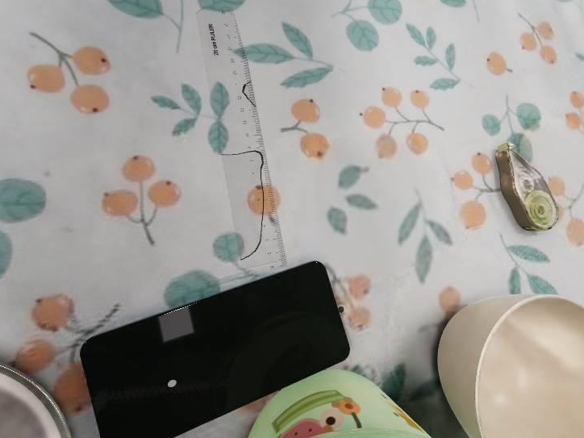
[request] Find the depth of the black smartphone @ (302, 335). Give it in millimetres.
[reply] 166
[request] Taking depth into account, what's the distance between the clear plastic ruler @ (220, 57) and the black smartphone @ (302, 335) (millimetres)?
[reply] 214
[request] I need the actual distance from the correction tape dispenser @ (516, 186) to the surface at (145, 263), not the on-screen one. Give it in millimetres.
[reply] 307
[request] In this image, which is closer: the surface at (335, 348) or the correction tape dispenser @ (516, 186)?
[reply] surface at (335, 348)
[request] Distance from camera to the surface at (521, 223) minus distance to the surface at (282, 131): what is it (millimetres)?
[reply] 35
[request] If I'm looking through this camera, how far away is the surface at (145, 263) (millimetres)?
[reply] 156
[request] Can you tell how far the surface at (472, 417) is from the camera (millimetres)?
[reply] 138
[request] distance from camera to the clear plastic ruler @ (220, 57) (millimetres)?
[reply] 177
